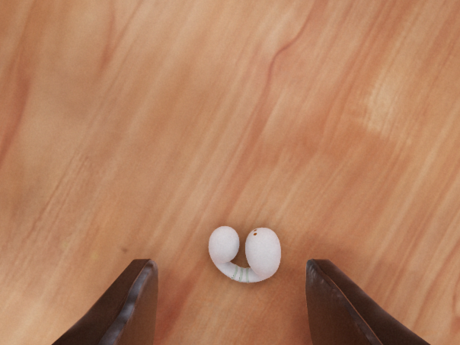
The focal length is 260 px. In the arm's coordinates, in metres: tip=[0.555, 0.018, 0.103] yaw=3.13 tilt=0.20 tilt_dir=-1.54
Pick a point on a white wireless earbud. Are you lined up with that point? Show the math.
White wireless earbud: at (228, 247)
Where the gripper would land: (230, 275)
Error right in the image: about -0.001 m
Error up in the image: about 0.013 m
Image right, in the arm's axes = (cos(yaw), sin(yaw)) = (cos(3.13), sin(3.13)) = (-1.000, 0.012)
Image up, in the arm's axes = (-sin(yaw), cos(yaw)) = (-0.012, -1.000)
Move = error right * image right + error up * image up = -0.001 * (-1.000, 0.012) + 0.013 * (-0.012, -1.000) = (0.001, -0.013) m
Goal = tip + move = (0.555, 0.018) + (0.001, -0.013) = (0.556, 0.005) m
Distance to move = sqrt(0.001^2 + (-0.013)^2) = 0.013 m
Lined up (within 0.02 m)? 0.013 < 0.02, so yes
